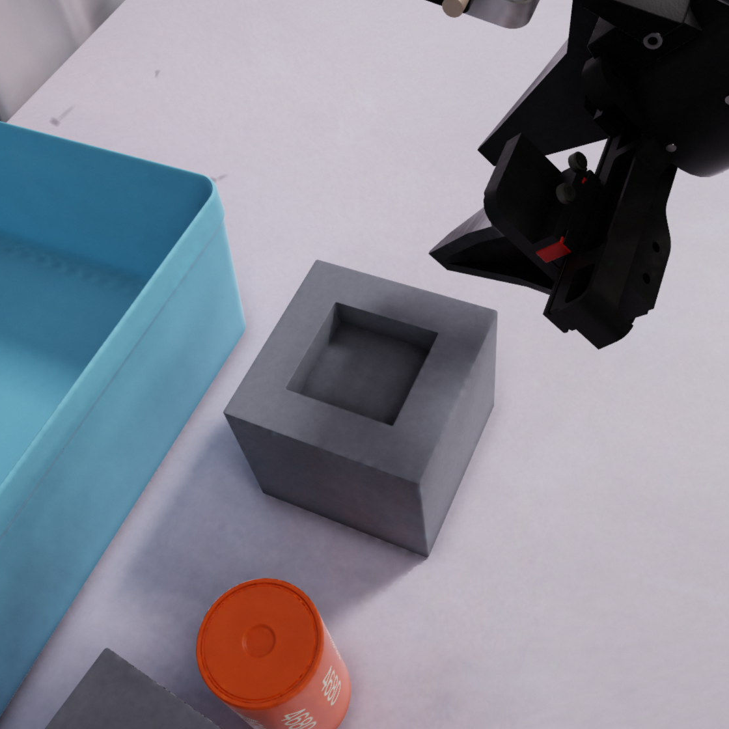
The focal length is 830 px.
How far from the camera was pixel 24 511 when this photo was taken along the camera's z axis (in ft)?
1.08

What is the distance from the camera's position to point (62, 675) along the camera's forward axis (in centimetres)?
37.7

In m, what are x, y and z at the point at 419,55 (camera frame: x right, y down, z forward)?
(0.039, -0.219, 0.596)

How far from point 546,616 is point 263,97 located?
0.40 m

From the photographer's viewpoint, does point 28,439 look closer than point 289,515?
No

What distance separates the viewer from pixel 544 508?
396 mm

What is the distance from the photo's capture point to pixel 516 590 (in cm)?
37.6

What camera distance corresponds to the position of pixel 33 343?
1.574 ft

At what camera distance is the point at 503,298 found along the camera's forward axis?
1.536 ft

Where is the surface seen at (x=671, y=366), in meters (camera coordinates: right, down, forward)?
(0.158, 0.001, 0.432)

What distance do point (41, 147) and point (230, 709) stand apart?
29.6 centimetres

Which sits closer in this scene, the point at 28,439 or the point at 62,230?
the point at 28,439

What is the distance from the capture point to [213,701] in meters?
0.36

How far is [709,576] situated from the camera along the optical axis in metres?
0.37

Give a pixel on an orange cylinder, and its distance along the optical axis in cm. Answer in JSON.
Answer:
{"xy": [283, 685], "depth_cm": 28.5}

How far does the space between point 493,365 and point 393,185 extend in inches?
7.10

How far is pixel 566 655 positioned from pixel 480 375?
0.414 feet

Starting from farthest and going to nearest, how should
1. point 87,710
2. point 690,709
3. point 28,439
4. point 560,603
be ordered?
point 28,439, point 560,603, point 690,709, point 87,710
